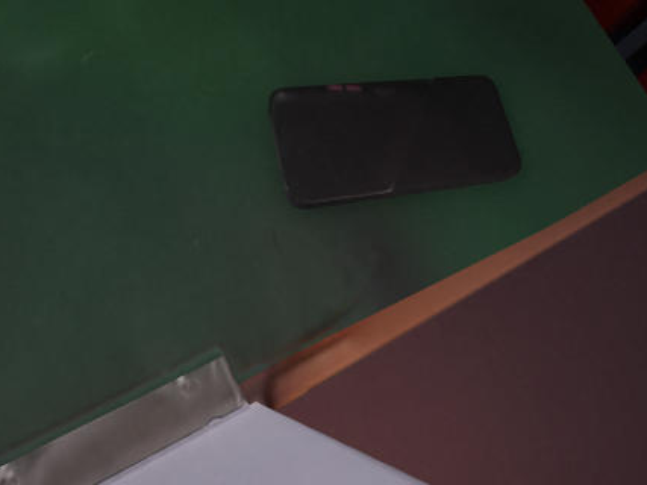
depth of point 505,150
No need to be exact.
12 in
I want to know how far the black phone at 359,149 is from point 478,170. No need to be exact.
3 in
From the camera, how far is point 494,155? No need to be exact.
12 in
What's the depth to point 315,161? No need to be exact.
11 in
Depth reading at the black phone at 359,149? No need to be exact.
12 in
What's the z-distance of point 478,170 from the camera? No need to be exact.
12 in
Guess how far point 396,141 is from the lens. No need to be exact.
12 in
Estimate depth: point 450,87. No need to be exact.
13 in
